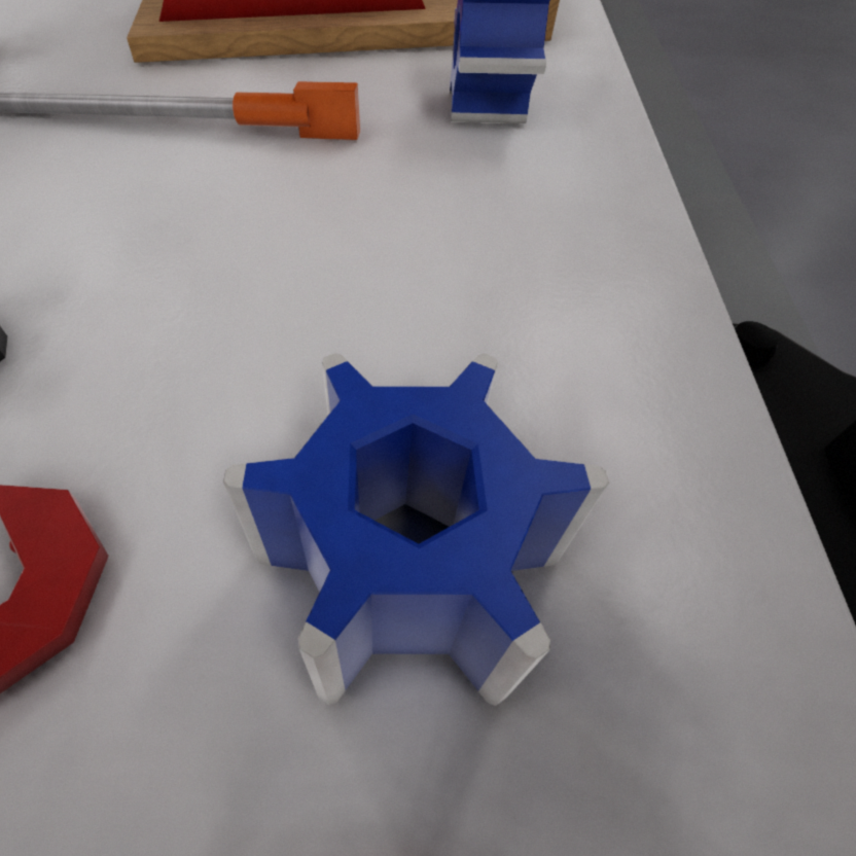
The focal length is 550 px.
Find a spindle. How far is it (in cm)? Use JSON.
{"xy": [319, 100], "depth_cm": 24.7}
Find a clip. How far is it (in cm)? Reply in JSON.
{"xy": [36, 630], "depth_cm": 11.4}
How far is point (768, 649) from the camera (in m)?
0.118
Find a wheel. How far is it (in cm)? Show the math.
Pixel: (520, 503)
Edge pixels: (309, 439), (545, 654)
Size in pixels = sqrt((545 - 309)^2 + (654 - 439)^2) = 319 px
True size: about 5.4 cm
Depth = focal length * true size / size in pixels = 550 * 5.4 / 319 = 9.3 cm
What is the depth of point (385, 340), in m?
0.177
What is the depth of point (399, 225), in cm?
21.7
